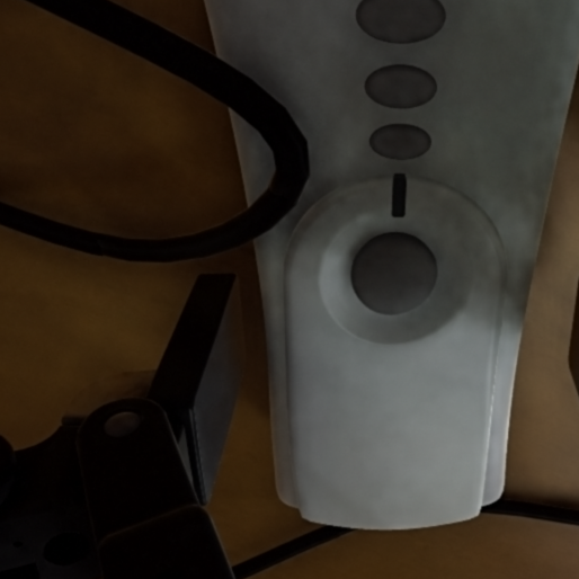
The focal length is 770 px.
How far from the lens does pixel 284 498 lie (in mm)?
166

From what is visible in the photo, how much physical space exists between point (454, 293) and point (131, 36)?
0.204 feet

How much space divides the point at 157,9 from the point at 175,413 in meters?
0.071

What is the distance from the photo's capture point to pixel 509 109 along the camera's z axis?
10.6cm

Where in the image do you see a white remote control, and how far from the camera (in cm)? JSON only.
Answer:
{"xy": [439, 203], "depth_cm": 11.2}

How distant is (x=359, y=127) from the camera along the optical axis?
0.359 ft

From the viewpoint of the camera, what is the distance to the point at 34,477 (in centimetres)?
10.8

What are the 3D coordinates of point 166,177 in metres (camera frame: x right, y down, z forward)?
(-0.024, -0.022, 0.153)

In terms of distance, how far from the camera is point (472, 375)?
13.2 centimetres

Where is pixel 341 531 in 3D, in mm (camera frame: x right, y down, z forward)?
(13, 56, 188)

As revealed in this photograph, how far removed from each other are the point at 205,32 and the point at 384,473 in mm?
89

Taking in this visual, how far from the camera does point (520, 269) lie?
0.396 feet

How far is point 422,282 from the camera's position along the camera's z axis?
11.9 cm

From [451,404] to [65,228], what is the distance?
0.078 metres

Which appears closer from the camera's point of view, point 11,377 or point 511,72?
point 511,72

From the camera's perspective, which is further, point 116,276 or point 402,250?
point 116,276

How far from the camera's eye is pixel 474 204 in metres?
0.113

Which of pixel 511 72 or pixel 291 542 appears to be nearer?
pixel 511 72
